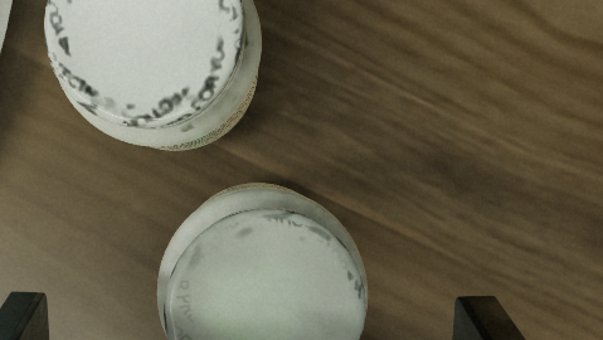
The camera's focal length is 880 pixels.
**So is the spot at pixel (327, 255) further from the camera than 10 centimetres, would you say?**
Yes

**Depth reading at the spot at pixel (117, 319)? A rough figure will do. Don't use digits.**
Twenty-five centimetres

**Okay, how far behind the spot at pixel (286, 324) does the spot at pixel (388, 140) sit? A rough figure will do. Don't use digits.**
Eight centimetres

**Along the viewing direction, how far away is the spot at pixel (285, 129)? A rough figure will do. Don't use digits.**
Twenty-five centimetres

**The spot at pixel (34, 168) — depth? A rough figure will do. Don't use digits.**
Twenty-five centimetres

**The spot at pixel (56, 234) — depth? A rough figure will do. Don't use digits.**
Twenty-five centimetres

